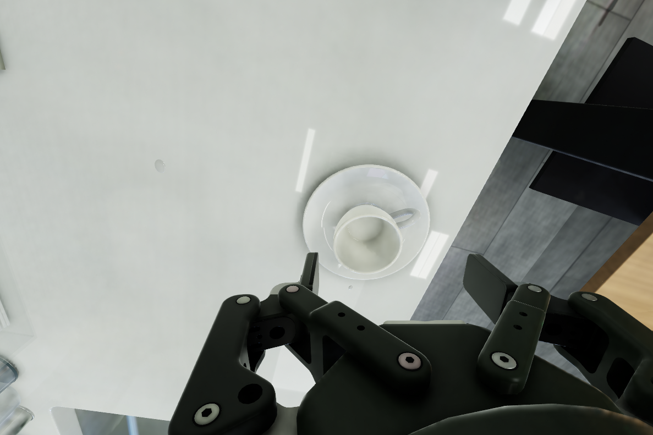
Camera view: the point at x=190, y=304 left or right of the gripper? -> Left.
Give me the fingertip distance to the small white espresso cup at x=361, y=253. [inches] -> Approximately 4.5 inches.
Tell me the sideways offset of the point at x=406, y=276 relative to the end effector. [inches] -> 1.9 inches right.
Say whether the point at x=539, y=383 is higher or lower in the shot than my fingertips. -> Lower.
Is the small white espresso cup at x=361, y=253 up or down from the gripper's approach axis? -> Down.
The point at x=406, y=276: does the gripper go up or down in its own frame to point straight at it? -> Down.
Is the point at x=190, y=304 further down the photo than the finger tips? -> Yes.
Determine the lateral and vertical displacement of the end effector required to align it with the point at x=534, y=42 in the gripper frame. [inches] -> 5.0 inches right, then 5.5 inches up.
